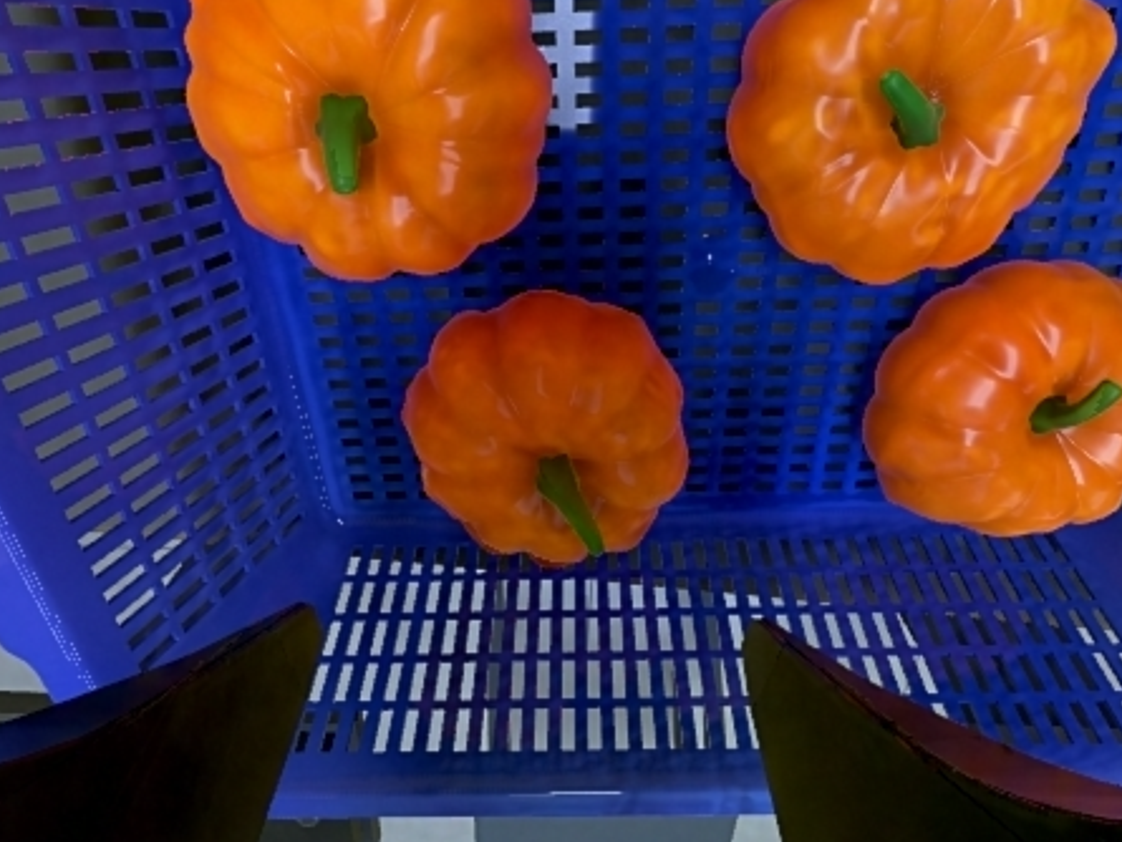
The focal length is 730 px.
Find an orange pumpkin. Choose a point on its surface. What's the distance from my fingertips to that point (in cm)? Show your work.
Where the fingertips would meet: at (531, 605), depth ~ 14.3 cm
Orange pumpkin: at (571, 386), depth ~ 18.8 cm
Ahead = object depth - fingertip depth = 18.8 - 14.3 = 4.5 cm
Right of the fingertips ~ 0.8 cm
Down from the fingertips ~ -4.8 cm
Straight-line distance = sqrt(ahead**2 + right**2 + down**2) = sqrt(4.5**2 + 0.8**2 + (-4.8)**2) = 6.6 cm
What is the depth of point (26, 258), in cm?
14.6
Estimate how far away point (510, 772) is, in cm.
19.9
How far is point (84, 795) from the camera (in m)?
0.08
